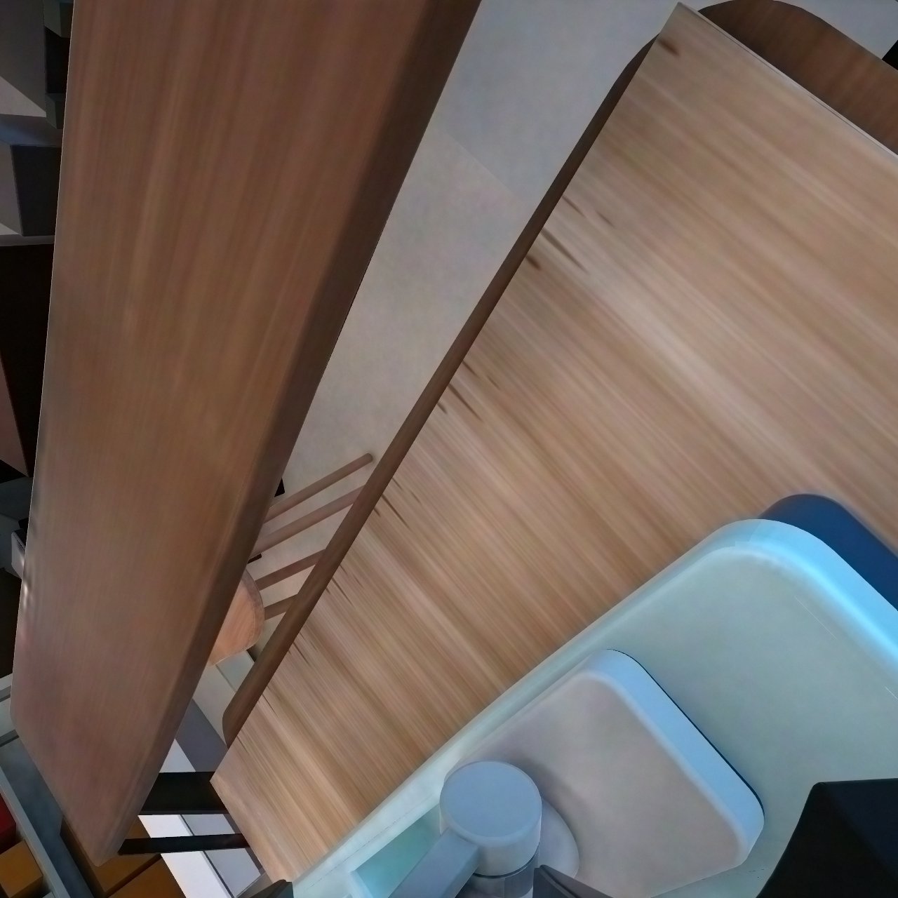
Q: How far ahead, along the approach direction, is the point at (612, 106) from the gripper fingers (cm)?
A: ~13.6 centimeters
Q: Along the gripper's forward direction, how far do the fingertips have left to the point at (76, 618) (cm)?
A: ~24.4 centimeters
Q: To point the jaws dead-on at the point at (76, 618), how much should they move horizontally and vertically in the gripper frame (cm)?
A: 18.9 centimeters left; 8.3 centimeters down
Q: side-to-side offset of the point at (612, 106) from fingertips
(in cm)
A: 6.9 centimeters right
